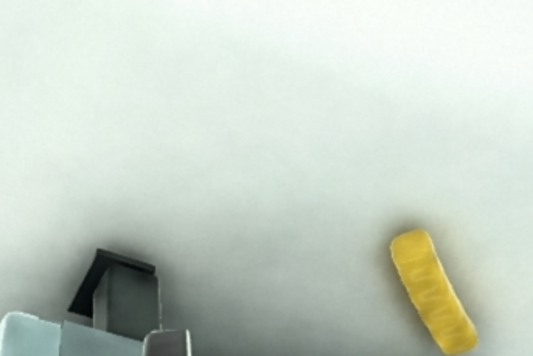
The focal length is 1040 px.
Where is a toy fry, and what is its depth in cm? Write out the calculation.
Pixel: (435, 311)
Edge pixels: (413, 303), (450, 285)
Span in the image = sqrt((450 - 413)**2 + (303 - 285)**2) = 41 px
Actual span ~ 1.2 cm
Distance = focal length * actual span / span in the image = 1040 * 1.2 / 41 = 30.4 cm
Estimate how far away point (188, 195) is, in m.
0.300
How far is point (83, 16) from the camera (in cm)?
25.6
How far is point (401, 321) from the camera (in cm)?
34.2
